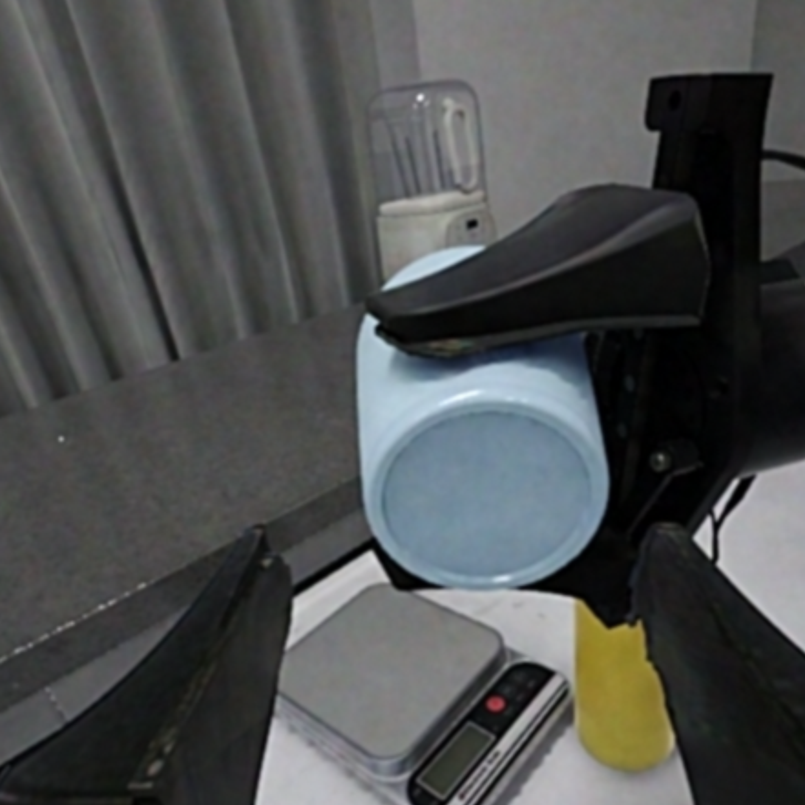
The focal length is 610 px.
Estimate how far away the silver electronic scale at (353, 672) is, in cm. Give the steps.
Physical span: about 14.2 cm
Opposite edges: (354, 771), (472, 618)
Apparent span = sqrt((472 - 354)^2 + (771 - 618)^2) = 193 px
Depth = focal length * physical span / apparent span = 610 * 14.2 / 193 = 44.9 cm
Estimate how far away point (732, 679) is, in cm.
10.3
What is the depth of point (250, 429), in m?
0.742
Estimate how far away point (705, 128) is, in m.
0.135
